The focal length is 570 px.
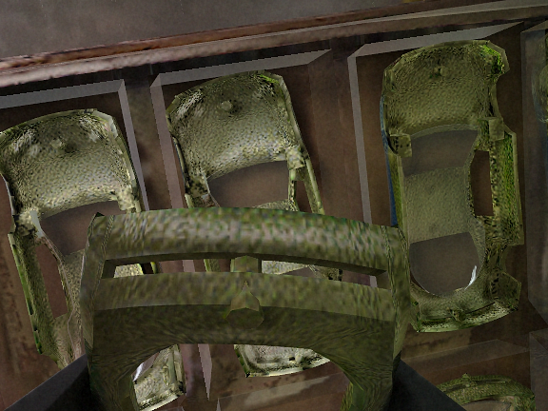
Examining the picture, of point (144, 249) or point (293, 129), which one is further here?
point (293, 129)

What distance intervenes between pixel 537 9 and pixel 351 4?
250 millimetres

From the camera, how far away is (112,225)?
0.083m

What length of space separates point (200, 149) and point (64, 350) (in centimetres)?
10.2

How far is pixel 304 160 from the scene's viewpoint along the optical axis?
23.6 cm

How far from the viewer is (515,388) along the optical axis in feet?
0.876

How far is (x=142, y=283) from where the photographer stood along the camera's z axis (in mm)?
76

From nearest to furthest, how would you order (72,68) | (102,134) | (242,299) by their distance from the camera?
(242,299) < (72,68) < (102,134)

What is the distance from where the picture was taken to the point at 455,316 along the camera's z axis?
266 millimetres

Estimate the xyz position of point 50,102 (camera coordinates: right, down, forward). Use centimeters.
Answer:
(-9.1, -4.2, 22.7)

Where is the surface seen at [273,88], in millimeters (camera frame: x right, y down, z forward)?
(0, -48, 232)

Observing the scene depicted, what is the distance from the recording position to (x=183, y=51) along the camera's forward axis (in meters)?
0.200

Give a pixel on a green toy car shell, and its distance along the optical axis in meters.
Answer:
[462, 272], 0.272 meters

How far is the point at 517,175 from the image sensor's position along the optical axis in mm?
245

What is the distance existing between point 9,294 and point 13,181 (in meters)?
0.051

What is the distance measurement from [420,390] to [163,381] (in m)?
0.170

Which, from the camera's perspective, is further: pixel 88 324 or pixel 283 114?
pixel 283 114

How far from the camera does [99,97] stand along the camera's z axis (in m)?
0.231
